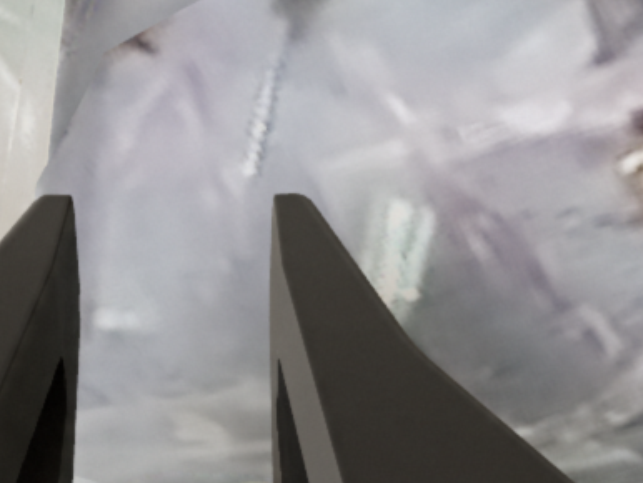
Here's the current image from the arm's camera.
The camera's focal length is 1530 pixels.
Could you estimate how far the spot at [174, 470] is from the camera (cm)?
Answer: Maybe 26.3 cm.
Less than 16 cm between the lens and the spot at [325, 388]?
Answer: yep
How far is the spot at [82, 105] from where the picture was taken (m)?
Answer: 0.222 m from the camera.
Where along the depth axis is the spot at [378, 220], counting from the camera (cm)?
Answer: 21.8 cm, roughly.
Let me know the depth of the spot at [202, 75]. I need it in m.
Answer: The spot at [202, 75] sits about 0.213 m away.
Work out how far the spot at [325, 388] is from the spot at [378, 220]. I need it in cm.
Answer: The distance is about 12.2 cm.
